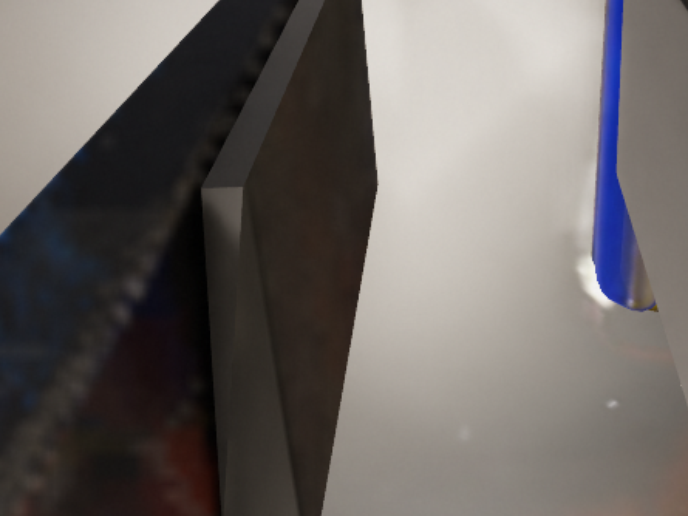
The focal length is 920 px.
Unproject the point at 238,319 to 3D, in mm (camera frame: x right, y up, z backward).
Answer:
(-5, -3, -46)

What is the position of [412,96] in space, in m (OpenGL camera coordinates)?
(0.010, 0.023, -0.130)

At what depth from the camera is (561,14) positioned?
0.395ft

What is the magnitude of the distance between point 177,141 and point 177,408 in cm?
1.3

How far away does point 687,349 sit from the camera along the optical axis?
2.62 inches

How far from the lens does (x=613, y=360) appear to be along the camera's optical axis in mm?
153

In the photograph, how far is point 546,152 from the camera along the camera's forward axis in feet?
0.435

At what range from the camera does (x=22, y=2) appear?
13.0 cm

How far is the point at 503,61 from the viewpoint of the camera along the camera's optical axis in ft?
0.412

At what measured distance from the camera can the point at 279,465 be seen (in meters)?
0.053

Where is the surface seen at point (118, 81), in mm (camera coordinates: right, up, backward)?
(-32, 26, -135)

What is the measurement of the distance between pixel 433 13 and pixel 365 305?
5.1 cm

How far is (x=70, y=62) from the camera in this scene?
0.134 meters

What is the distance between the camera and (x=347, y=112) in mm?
78

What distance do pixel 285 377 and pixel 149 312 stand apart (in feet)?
0.051
